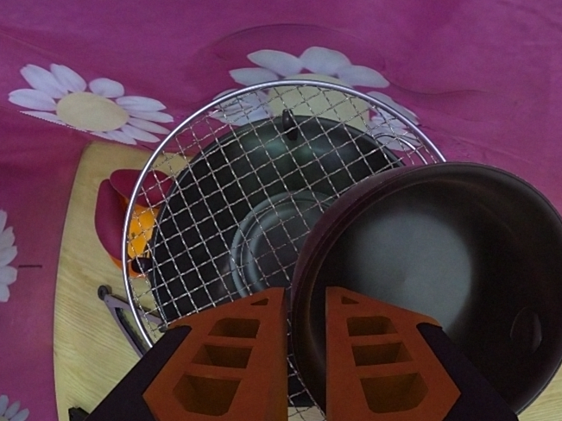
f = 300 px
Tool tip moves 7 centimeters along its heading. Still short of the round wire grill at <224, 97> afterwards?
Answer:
yes
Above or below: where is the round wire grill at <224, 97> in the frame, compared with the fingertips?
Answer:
above
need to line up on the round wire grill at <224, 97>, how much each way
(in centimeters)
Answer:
6.6 left, 3.5 up
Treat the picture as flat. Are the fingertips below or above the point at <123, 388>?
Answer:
above
